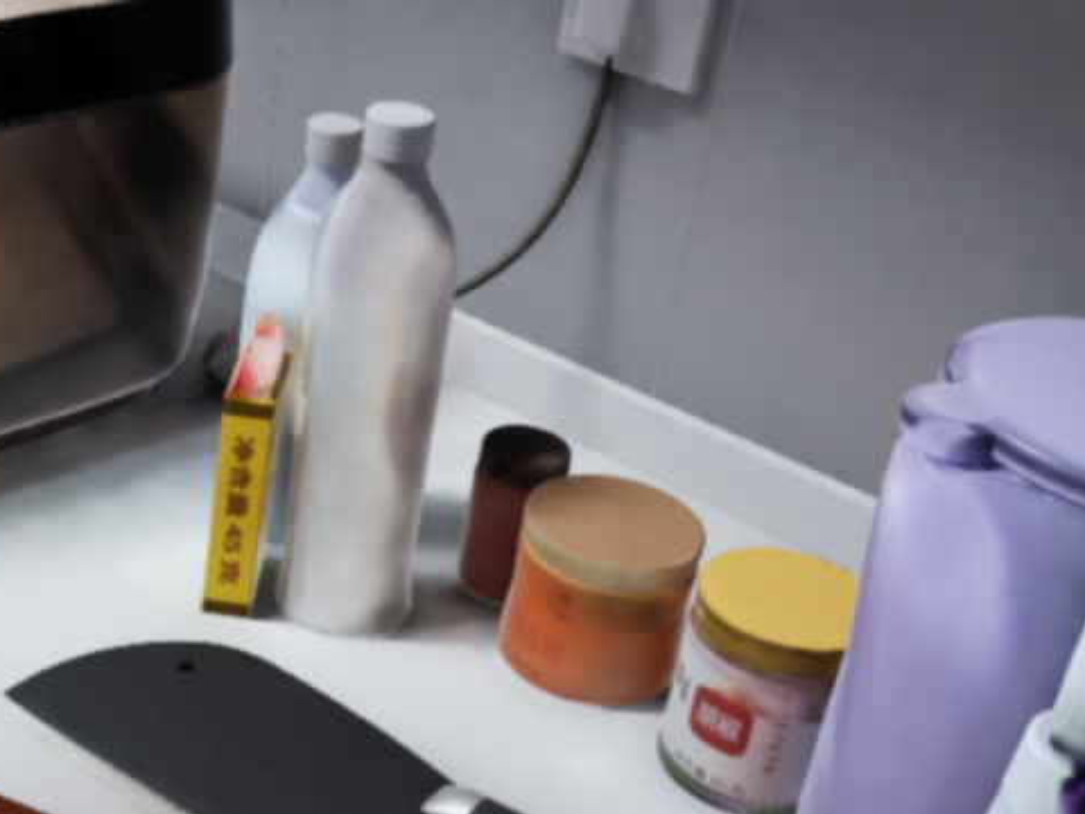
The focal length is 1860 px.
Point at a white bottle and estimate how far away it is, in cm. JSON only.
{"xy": [346, 582], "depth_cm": 86.1}
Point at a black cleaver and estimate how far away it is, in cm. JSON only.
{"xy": [215, 735], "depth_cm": 78.8}
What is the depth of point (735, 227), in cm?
97.5
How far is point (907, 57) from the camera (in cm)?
88.7
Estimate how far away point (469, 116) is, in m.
1.062
